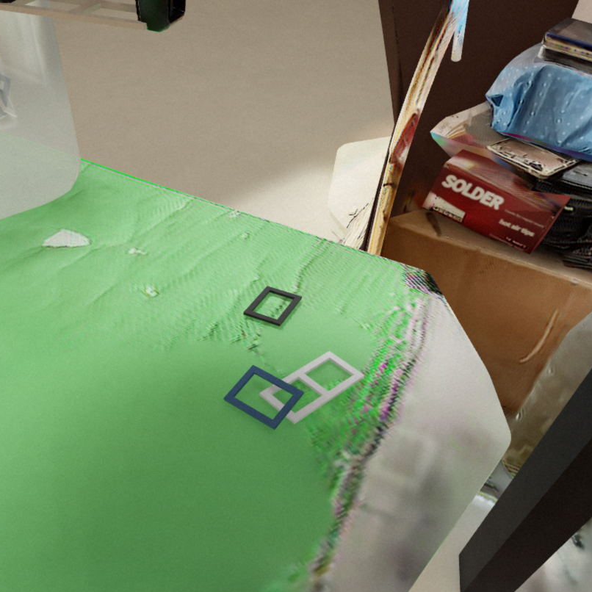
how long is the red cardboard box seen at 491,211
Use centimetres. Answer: 13.2
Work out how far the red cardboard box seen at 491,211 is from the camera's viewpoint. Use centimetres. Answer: 62.0
